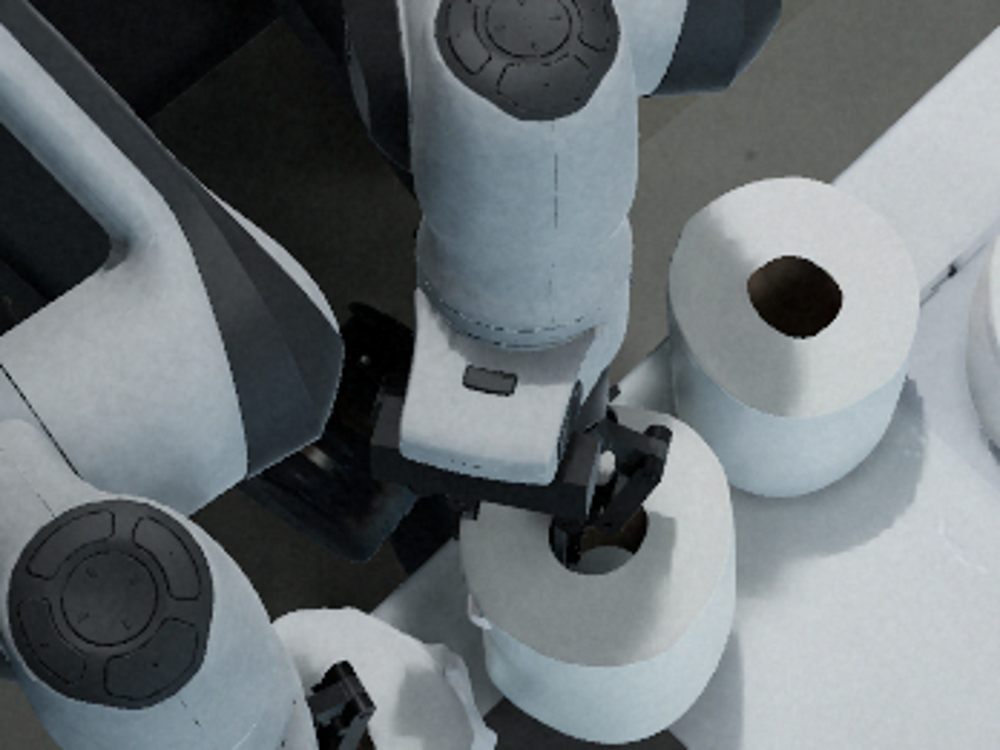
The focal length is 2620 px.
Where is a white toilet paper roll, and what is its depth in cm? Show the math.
Position in the image: (768, 432)
Edges: (793, 178), (793, 496)
Apparent span = 496 − 178 = 318 px
Actual span ≈ 16.3 cm
Distance from the camera = focal length × actual span / apparent span = 2620 × 16.3 / 318 = 134.3 cm
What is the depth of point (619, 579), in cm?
118.8
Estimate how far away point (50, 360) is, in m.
0.950
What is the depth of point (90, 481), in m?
0.942
